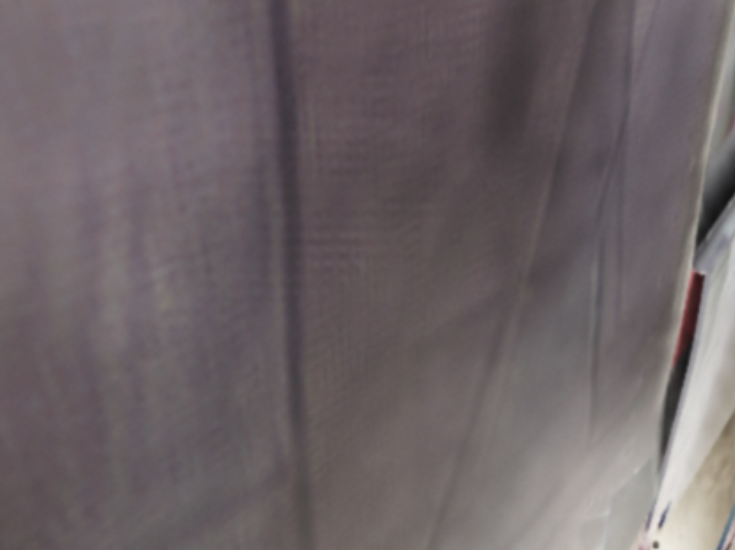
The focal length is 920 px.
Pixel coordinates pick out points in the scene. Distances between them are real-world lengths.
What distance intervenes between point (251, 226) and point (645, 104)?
0.280 feet

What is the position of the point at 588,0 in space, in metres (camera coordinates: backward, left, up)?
(-0.118, -0.029, 0.035)

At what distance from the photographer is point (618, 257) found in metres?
0.15

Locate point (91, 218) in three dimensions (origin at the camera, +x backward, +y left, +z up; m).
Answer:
(-0.071, 0.021, 0.004)

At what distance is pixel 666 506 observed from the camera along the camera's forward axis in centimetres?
29.3

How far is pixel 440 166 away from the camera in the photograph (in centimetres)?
10.2

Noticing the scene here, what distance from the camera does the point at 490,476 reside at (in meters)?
0.14

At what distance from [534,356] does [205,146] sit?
0.08 metres

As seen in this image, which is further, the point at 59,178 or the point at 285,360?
the point at 285,360

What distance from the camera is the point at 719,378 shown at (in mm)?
265

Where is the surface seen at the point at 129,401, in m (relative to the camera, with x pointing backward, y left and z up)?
(-0.078, 0.020, -0.011)

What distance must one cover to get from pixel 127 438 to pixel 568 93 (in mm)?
74

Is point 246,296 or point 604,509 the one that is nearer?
point 246,296

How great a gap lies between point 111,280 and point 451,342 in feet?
0.18

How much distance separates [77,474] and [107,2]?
0.04m

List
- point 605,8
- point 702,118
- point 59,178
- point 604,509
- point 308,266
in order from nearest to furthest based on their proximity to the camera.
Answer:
point 59,178
point 308,266
point 605,8
point 702,118
point 604,509

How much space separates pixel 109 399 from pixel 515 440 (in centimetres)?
8.2

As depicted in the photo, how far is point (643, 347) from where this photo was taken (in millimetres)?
181

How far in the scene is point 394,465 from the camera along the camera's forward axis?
0.12m

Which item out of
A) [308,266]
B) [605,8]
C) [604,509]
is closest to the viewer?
[308,266]

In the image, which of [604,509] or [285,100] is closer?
[285,100]

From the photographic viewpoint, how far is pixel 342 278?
0.311 ft

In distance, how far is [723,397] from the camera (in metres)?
0.29
